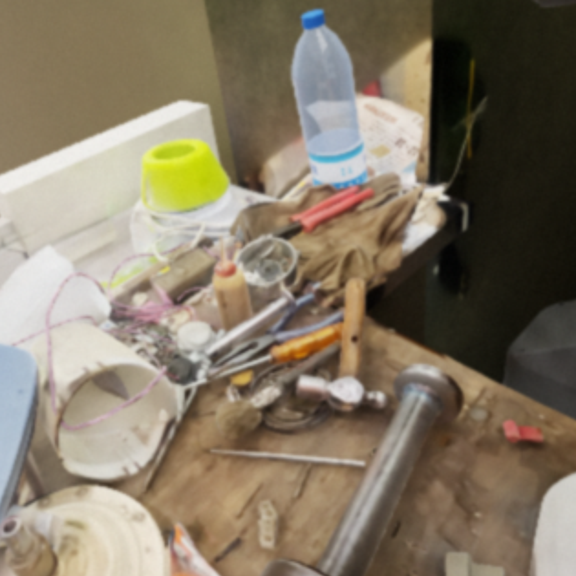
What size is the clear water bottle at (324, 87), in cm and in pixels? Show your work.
Real span: about 23.3 cm
Edge pixels: (315, 27), (340, 188)
Span in the image = sqrt((340 - 315)^2 + (188 - 27)^2) = 163 px
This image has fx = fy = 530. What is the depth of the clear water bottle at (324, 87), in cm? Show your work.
Distance from the camera = focal length * real span / span in the image = 530 * 23.3 / 163 = 75.8 cm
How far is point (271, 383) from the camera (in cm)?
56.2
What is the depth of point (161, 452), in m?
0.52
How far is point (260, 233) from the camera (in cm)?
76.1
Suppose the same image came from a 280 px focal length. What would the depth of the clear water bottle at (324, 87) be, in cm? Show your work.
Distance from the camera = focal length * real span / span in the image = 280 * 23.3 / 163 = 40.0 cm
